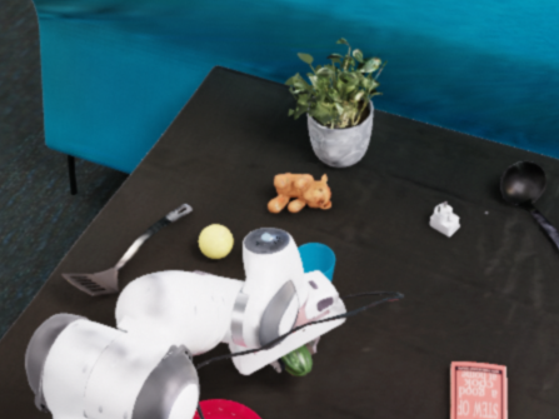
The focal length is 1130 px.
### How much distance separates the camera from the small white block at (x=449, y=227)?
2.1 m, roughly.

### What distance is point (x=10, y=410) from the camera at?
That's 1.9 m.

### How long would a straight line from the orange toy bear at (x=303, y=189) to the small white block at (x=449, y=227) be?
That's roughly 0.3 m.

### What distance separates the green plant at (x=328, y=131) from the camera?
That's 2.2 m.

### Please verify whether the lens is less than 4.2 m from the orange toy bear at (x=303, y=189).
yes

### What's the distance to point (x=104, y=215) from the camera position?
It's about 2.2 m away.

